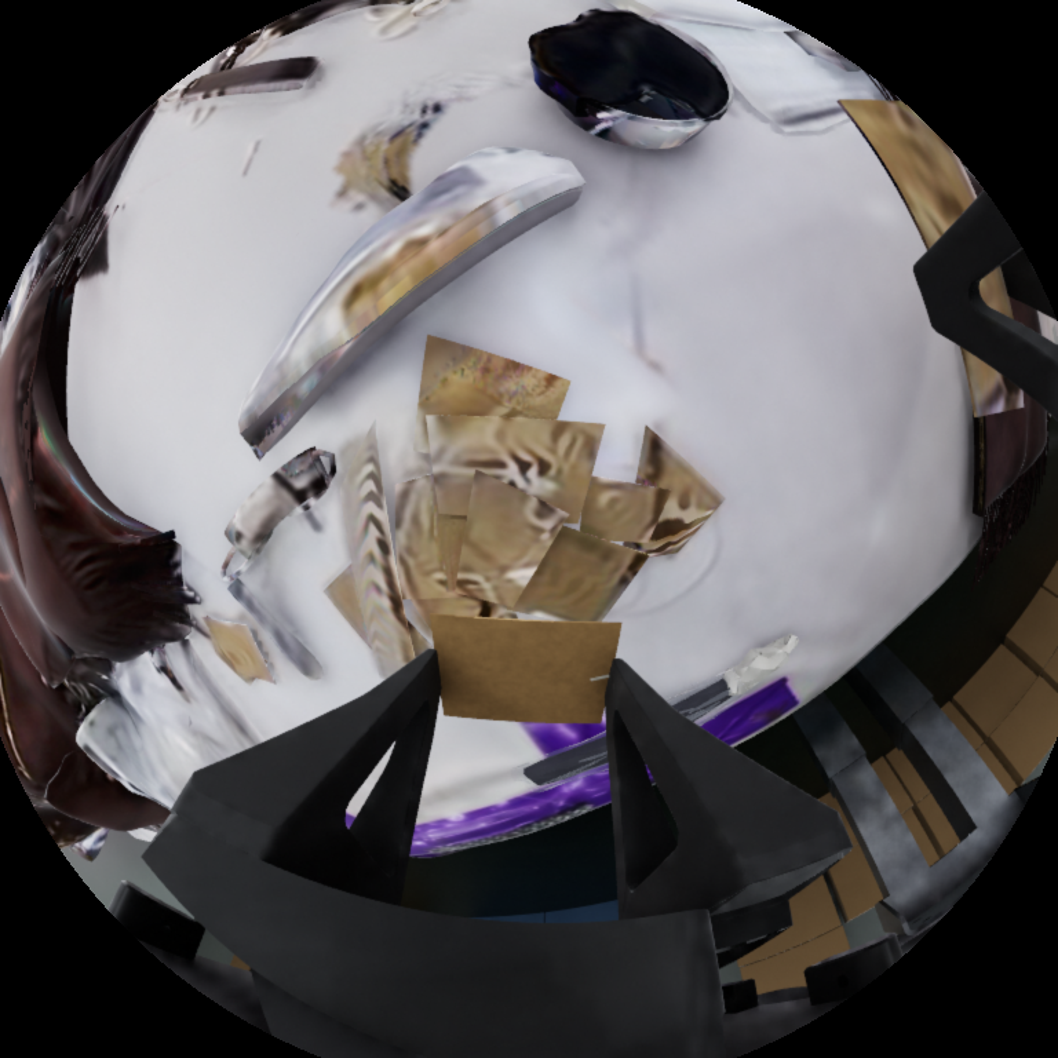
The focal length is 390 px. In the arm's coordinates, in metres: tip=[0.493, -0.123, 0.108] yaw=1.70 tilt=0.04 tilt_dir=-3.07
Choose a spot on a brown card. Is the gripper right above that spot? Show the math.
Brown card: pixel (498, 573)
Spot straight below the gripper: (531, 558)
Gap right in the picture ≈ -0.015 m
Gap up in the picture ≈ -0.009 m
Picture right, in the arm's axes = (cos(yaw), sin(yaw)) = (cos(1.70), sin(1.70)) = (-0.129, 0.992)
Picture up, in the arm's axes = (-sin(yaw), cos(yaw)) = (-0.992, -0.129)
Move = gap right × picture right + gap up × picture up = -0.015 × (-0.129, 0.992) + (-0.009) × (-0.992, -0.129) = (0.011, -0.014) m
Goal = tip + move = (0.493, -0.123) + (0.011, -0.014) = (0.504, -0.137) m
Distance to move = √(0.011² + (-0.014)²) = 0.018 m
Lined up (within 0.02 m)? 0.018 < 0.02, so yes
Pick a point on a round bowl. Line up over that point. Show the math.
Round bowl: pixel (628, 123)
Spot straight below the gripper: (531, 558)
Gap right in the picture ≈ 0.030 m
Gap up in the picture ≈ 0.196 m
Picture right, in the arm's axes = (cos(yaw), sin(yaw)) = (cos(1.70), sin(1.70)) = (-0.129, 0.992)
Picture up, in the arm's axes = (-sin(yaw), cos(yaw)) = (-0.992, -0.129)
Move = gap right × picture right + gap up × picture up = 0.030 × (-0.129, 0.992) + 0.196 × (-0.992, -0.129) = (-0.198, 0.004) m
Goal = tip + move = (0.493, -0.123) + (-0.198, 0.004) = (0.295, -0.119) m
Distance to move = √((-0.198)² + 0.004²) = 0.198 m
Lined up already (within 0.02 m)? 0.198 ≥ 0.02, so no
